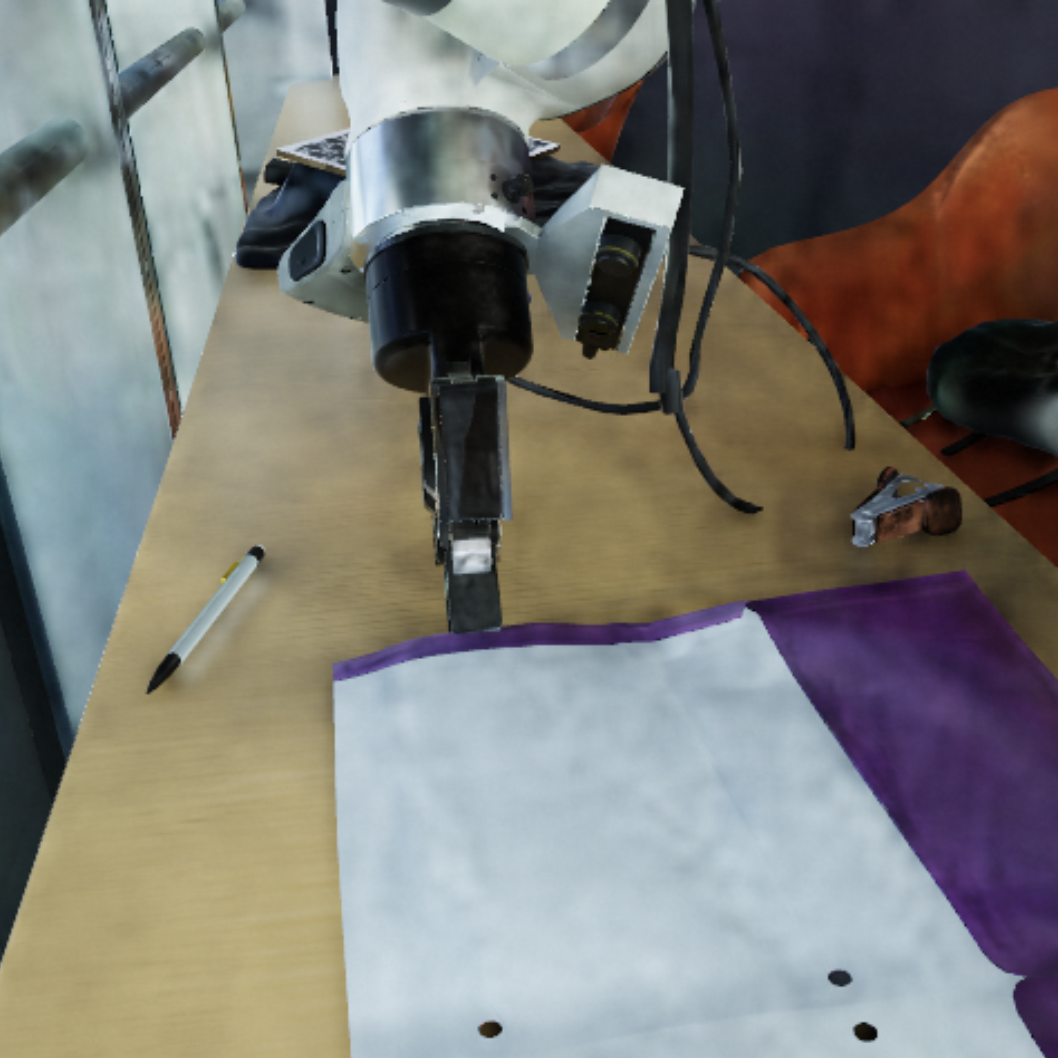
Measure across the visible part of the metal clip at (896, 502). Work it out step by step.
Real size ≈ 5.2 cm
Opposite edges: (855, 509), (959, 494)
Size in pixels = √((959 - 855)² + (509 - 494)²) = 105 px
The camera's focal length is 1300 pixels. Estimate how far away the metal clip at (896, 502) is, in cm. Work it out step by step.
Distance = focal length × real size / size in pixels = 1300 × 5.2 / 105 = 64.4 cm
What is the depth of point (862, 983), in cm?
38.8
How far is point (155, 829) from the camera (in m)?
0.497
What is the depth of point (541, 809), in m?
0.482
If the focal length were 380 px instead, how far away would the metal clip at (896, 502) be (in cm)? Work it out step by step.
Distance = focal length × real size / size in pixels = 380 × 5.2 / 105 = 18.8 cm
